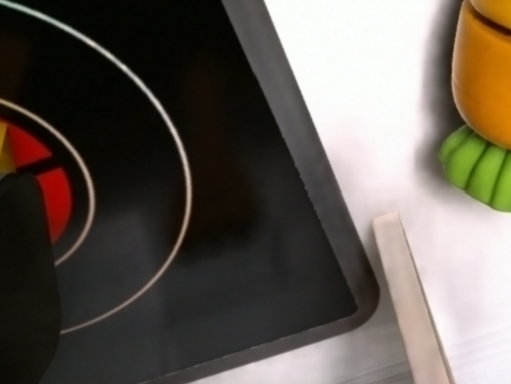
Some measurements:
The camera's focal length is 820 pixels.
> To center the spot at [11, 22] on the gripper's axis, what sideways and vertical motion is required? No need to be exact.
6 centimetres left, then 1 centimetre up
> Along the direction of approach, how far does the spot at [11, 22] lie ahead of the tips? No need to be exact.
approx. 9 centimetres
